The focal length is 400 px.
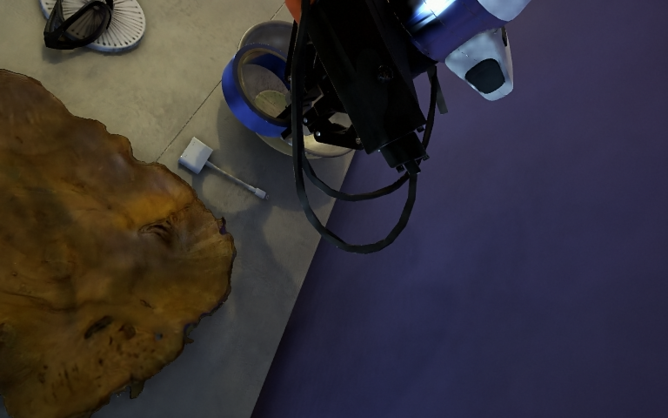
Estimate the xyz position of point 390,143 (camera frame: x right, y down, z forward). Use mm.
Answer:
(33, -38, 227)

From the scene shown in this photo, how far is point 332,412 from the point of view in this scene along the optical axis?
35.4cm

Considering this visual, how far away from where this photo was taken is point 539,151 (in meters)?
0.334

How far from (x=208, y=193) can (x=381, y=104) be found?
0.295 meters

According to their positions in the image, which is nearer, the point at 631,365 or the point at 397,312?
the point at 631,365

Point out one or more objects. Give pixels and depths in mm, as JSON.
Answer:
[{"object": "black sunglasses", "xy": [70, 36], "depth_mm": 398}, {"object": "blue tape roll", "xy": [230, 84], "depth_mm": 380}, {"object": "white adaptor cable", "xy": [198, 152], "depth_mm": 459}]

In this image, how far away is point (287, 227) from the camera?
1.682ft

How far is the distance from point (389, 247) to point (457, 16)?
0.820 ft

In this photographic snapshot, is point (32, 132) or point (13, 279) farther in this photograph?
point (32, 132)

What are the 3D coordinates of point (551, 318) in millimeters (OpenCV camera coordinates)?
(135, 68, 245)

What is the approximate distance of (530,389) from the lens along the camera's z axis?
0.231 meters

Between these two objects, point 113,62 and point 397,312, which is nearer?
point 397,312

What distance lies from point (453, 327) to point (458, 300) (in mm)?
22

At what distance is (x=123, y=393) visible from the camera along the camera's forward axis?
349 millimetres

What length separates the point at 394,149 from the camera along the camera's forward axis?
0.746 ft

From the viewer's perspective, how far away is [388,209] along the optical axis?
480 millimetres

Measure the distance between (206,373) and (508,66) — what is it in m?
0.384

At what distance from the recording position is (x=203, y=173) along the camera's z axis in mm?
466
